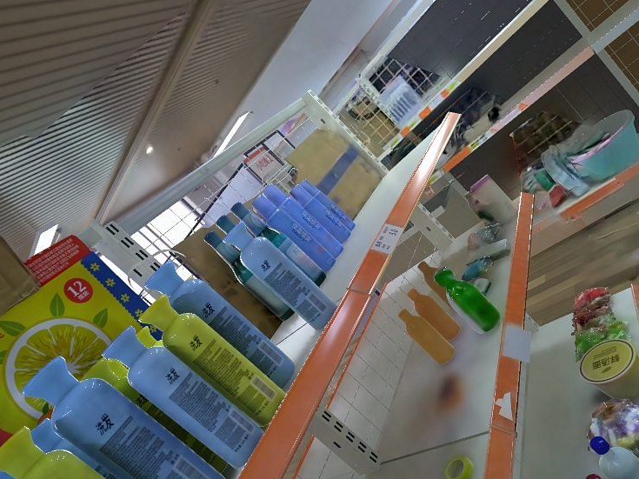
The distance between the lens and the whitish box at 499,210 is 1.331 meters.
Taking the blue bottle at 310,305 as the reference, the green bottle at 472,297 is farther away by 0.303 meters.
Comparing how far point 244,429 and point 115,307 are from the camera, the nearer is point 244,429.
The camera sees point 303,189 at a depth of 1.137 meters.
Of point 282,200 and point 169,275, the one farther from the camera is point 282,200.
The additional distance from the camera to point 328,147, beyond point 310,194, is 0.282 meters.
